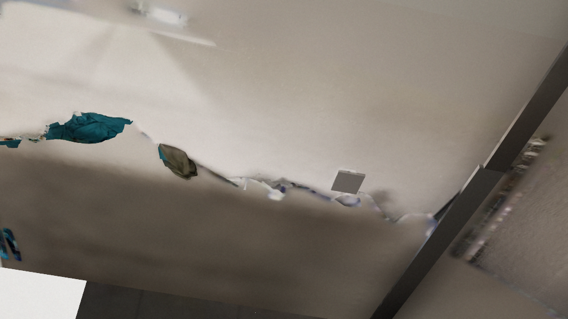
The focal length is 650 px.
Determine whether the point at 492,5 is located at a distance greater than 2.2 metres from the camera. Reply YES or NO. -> NO
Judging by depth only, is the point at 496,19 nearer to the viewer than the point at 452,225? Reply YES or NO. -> YES
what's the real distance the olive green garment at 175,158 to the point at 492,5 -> 1.1 metres
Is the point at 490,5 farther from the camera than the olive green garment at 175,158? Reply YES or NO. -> NO
